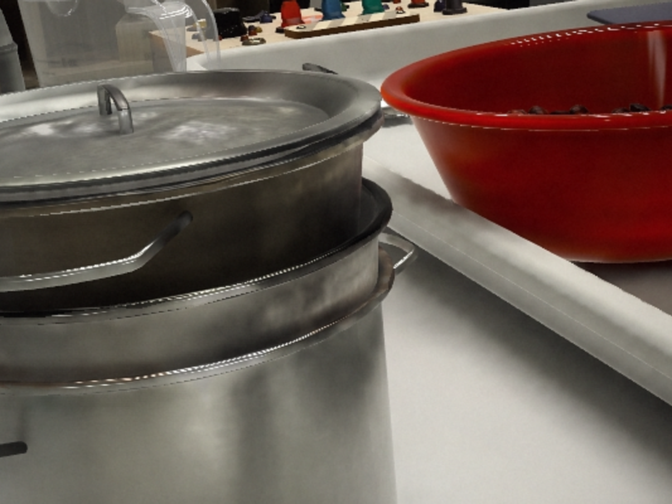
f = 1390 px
From the lens, pixel (271, 204) is about 225 millimetres away.
The camera's distance to pixel (385, 224) is greater than its distance to pixel (150, 197) by 37 millimetres.
Measured from the camera, the closer of pixel (120, 234) and pixel (357, 489) is pixel (120, 234).
From the look of it, pixel (286, 376) is 232 millimetres from the camera.
The straight-line distance between pixel (286, 376) and pixel (150, 197) is 41 millimetres.
The image puts pixel (188, 461) at a depth of 227 millimetres.
The real-world distance between pixel (120, 234) and pixel (188, 461) is approximately 40 millimetres.
